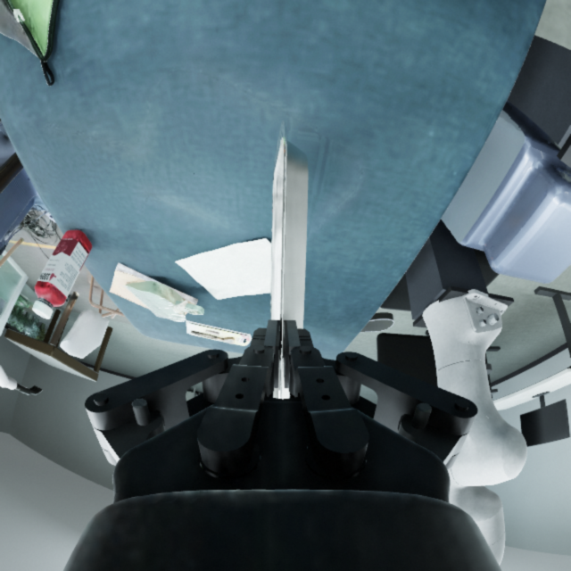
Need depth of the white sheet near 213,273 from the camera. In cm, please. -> approx. 54.0 centimetres
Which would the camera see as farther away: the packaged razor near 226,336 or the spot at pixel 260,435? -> the packaged razor near 226,336
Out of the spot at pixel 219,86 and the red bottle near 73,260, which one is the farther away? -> the red bottle near 73,260
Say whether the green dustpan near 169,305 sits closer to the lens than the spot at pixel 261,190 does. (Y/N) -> N
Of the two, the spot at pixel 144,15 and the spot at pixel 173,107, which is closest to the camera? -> the spot at pixel 144,15
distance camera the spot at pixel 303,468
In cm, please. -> approx. 5.4 centimetres
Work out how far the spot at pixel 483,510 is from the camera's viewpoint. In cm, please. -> approx. 30.1 centimetres
